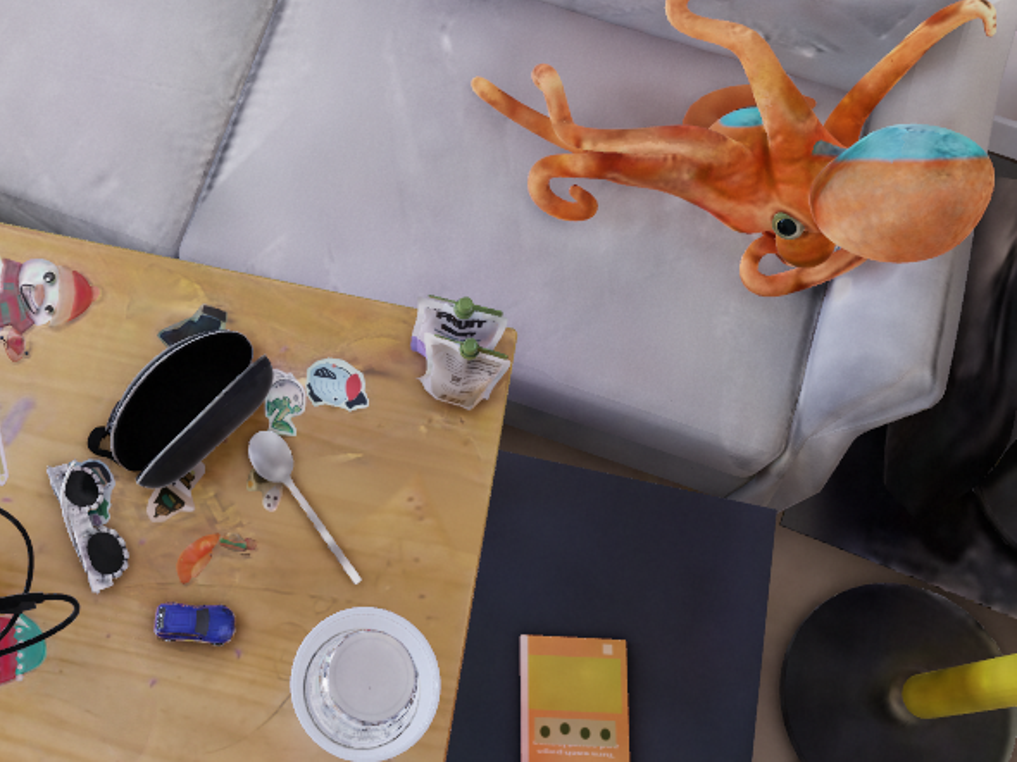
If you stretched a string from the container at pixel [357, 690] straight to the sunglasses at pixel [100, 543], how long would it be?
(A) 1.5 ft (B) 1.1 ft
B

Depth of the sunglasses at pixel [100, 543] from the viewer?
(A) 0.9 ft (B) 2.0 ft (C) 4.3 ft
C

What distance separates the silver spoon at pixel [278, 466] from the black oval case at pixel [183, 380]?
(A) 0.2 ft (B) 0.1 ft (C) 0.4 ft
C

